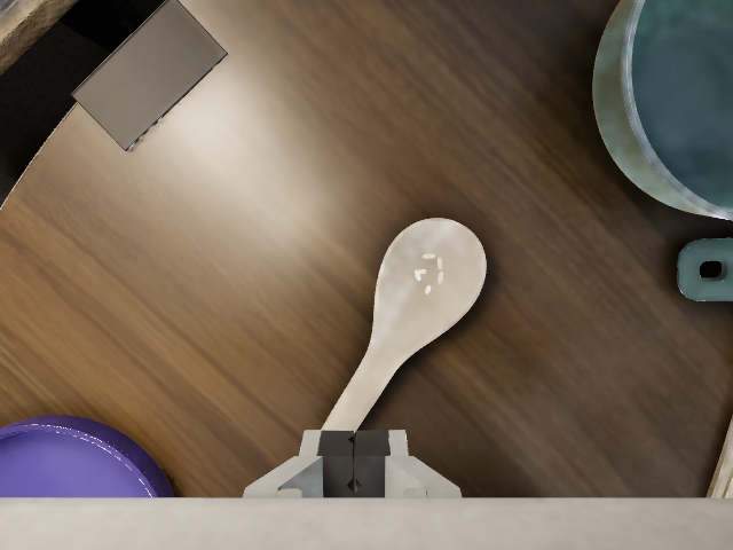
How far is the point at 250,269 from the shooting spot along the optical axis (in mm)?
226

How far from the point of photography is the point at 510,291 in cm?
22.7

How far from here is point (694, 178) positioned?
0.214 meters

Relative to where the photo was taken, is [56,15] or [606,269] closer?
[606,269]

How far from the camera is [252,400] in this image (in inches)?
9.15

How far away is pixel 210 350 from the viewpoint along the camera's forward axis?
0.755 feet

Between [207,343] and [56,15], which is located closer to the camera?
[207,343]

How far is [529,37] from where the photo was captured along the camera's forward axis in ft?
0.709

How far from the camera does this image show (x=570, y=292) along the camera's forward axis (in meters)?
0.227

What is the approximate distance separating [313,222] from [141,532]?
13.2cm

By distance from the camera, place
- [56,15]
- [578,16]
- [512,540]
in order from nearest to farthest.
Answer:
[512,540] → [578,16] → [56,15]

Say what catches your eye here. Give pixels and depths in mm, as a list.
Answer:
- teal measuring cup (706,251): 215 mm
- spoon (431,277): 225 mm

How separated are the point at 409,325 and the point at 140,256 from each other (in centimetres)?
10.6

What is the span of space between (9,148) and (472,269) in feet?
4.477

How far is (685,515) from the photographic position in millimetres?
119

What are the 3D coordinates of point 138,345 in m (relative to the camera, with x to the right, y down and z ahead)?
(-0.089, 0.027, 0.230)

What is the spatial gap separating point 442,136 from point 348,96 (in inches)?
1.49

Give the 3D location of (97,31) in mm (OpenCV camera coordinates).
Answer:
(-444, -402, 980)
